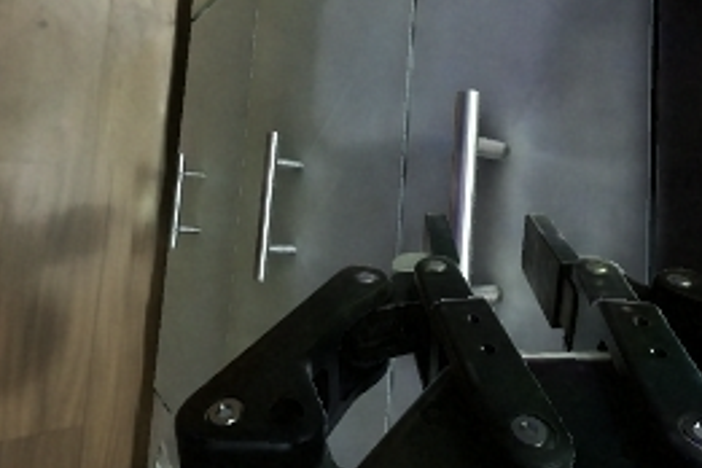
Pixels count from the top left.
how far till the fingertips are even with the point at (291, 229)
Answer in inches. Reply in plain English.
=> The point at (291, 229) is 9.6 inches ahead.
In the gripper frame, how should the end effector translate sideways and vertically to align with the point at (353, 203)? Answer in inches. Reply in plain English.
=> You'd move 2.5 inches to the left and 2.2 inches down.
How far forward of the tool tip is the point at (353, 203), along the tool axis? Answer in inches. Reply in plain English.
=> That'd be 7.2 inches.
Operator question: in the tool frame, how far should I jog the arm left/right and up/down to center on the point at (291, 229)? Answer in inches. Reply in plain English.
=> In gripper coordinates, pointing the fingers straight at the point at (291, 229) calls for a shift of 5.0 inches to the left and 4.2 inches down.
